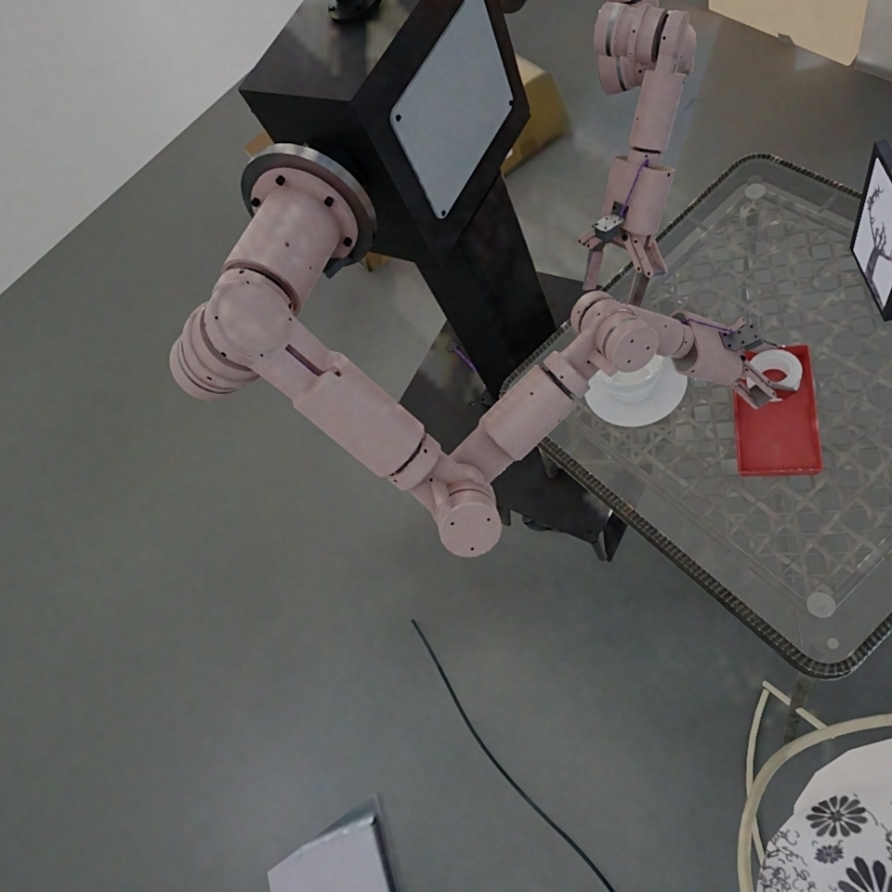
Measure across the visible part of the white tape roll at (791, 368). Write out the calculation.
Physical span ~ 6.5 cm
Edge pixels: (758, 354), (800, 377)
Apparent span = sqrt((800 - 758)**2 + (377 - 354)**2) = 48 px
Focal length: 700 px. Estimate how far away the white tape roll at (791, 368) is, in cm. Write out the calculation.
Depth = focal length * physical span / apparent span = 700 * 6.5 / 48 = 94.8 cm
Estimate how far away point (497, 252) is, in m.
1.12
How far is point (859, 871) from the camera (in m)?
0.89
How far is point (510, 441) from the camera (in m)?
0.79
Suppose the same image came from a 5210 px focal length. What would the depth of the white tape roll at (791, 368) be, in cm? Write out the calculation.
Depth = focal length * physical span / apparent span = 5210 * 6.5 / 48 = 705.5 cm
